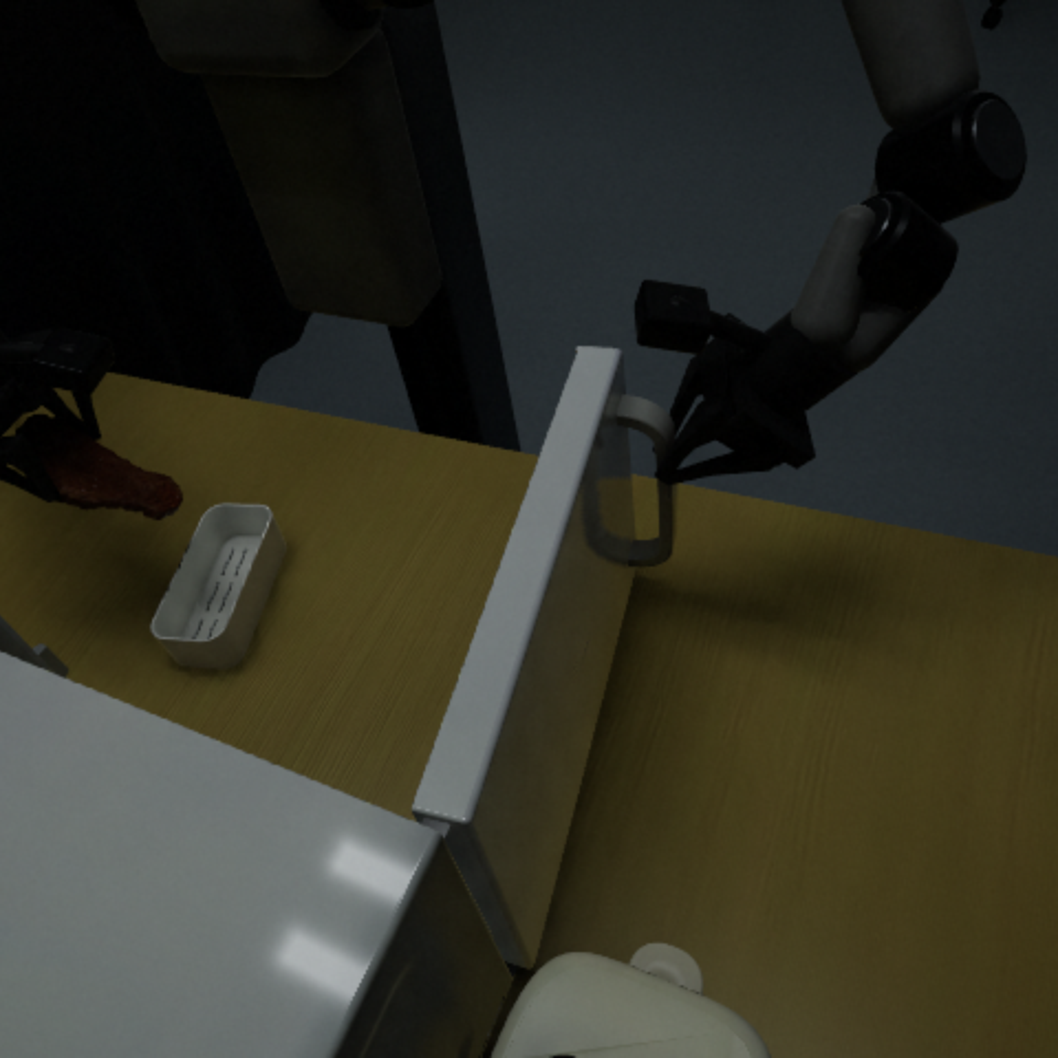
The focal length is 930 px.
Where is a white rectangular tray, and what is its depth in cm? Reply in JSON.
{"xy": [225, 585], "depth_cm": 89.6}
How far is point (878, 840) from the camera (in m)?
0.633
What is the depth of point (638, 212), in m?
2.412
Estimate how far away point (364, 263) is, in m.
0.938
